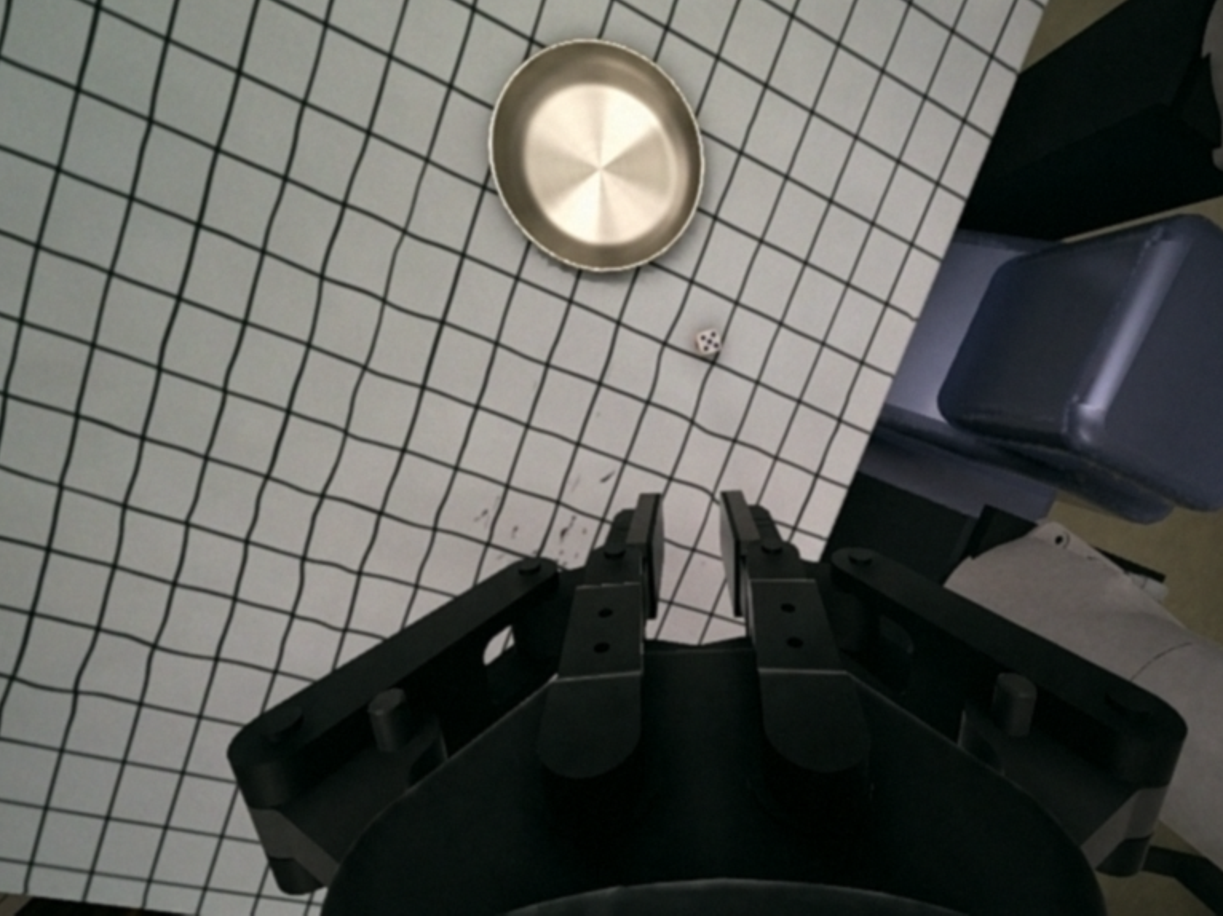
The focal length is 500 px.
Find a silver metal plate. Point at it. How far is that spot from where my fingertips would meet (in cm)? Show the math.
Where the fingertips would meet: pixel (692, 530), depth ≈ 15.4 cm
Silver metal plate: pixel (581, 185), depth ≈ 33.5 cm
Forward = object depth - fingertip depth = 33.5 - 15.4 = 18.1 cm
Right of the fingertips ≈ -7.0 cm
Down from the fingertips ≈ -20.3 cm
Straight-line distance = sqrt(forward^2 + right^2 + down^2) = sqrt(18.1^2 + (-7.0)^2 + (-20.3)^2) = 28.1 cm
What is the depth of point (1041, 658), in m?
0.08
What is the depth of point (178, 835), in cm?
36.7
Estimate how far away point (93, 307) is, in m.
0.30
